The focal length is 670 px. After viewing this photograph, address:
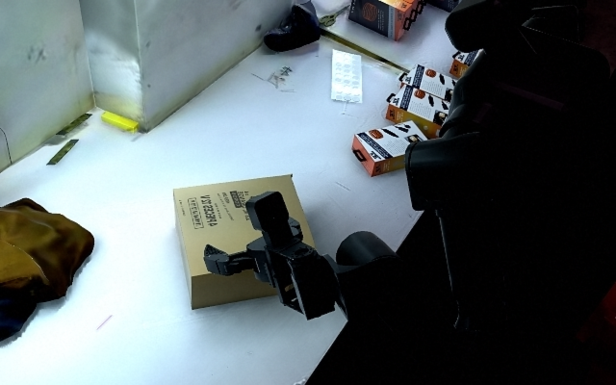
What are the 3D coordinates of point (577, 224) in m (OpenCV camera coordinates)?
(0.492, 0.059, 1.225)

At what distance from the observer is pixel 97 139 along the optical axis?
5.148 feet

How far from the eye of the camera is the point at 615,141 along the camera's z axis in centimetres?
108.8

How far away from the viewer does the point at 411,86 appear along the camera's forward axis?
1.753 metres

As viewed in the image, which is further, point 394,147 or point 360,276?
point 394,147

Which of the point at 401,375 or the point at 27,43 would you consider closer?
the point at 27,43

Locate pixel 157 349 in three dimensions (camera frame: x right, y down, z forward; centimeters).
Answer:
(-27.2, 28.4, 121.6)

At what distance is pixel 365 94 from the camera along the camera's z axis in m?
1.789

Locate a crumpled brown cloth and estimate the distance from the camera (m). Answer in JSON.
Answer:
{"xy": [38, 265], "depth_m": 1.220}

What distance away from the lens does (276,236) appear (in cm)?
95.8

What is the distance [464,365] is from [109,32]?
100.4 centimetres

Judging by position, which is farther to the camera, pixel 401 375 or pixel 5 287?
pixel 401 375

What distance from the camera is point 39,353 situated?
1187mm

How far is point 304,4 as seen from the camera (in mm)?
2006

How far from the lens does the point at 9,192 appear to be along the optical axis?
4.692 ft

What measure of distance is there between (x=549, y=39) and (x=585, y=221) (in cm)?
33.3

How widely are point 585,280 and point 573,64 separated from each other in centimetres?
42.2

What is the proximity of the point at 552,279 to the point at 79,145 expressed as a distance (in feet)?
3.516

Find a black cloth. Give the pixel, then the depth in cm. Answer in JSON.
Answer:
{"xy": [302, 20], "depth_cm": 192.3}

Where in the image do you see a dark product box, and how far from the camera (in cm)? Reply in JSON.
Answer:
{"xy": [392, 15], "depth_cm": 190.4}

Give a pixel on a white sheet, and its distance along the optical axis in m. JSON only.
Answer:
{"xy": [350, 67], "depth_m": 1.861}
